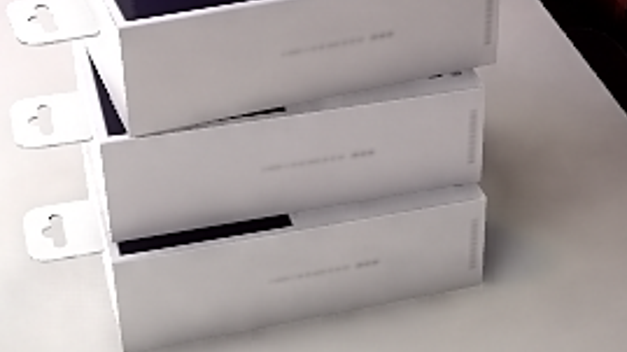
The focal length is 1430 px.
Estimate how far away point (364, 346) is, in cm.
61.8
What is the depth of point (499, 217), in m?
0.701
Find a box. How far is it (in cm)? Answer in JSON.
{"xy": [285, 31], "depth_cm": 57.2}
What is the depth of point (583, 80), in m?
0.816
